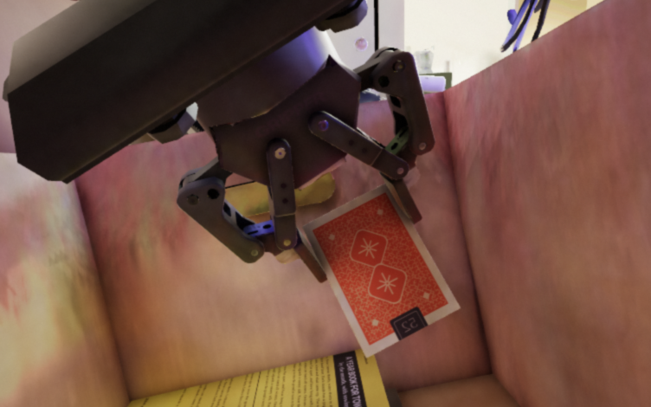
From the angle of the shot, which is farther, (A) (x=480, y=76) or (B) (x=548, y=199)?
(A) (x=480, y=76)

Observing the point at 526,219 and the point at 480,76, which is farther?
the point at 480,76

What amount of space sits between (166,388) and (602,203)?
1.123 ft

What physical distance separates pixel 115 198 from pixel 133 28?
10.29 inches

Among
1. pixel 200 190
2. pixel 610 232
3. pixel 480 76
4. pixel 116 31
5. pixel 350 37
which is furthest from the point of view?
pixel 350 37

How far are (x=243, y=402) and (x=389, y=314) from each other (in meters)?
0.145

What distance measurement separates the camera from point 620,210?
15.1 centimetres

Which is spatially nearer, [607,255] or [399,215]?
[607,255]

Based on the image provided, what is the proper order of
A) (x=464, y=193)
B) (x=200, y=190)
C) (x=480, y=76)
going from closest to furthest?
(x=200, y=190)
(x=480, y=76)
(x=464, y=193)

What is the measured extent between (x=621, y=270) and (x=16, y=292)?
0.323 m

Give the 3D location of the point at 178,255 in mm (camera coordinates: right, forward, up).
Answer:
(-122, 318, -43)

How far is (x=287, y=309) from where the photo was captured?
0.327m

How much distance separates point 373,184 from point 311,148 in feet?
0.424

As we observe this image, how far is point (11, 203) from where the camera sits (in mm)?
241

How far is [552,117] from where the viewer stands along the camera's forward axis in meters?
0.180

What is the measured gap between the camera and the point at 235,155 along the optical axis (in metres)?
0.190

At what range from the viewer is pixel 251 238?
8.40 inches

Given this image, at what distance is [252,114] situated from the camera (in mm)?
160

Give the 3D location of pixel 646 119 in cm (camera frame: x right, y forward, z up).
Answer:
(11.3, 13.1, 3.0)

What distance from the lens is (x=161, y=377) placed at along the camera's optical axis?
32.6 centimetres

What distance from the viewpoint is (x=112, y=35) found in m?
0.083

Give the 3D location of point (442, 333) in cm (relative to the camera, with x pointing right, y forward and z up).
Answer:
(10.4, 33.2, -11.5)

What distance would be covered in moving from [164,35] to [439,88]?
803 mm
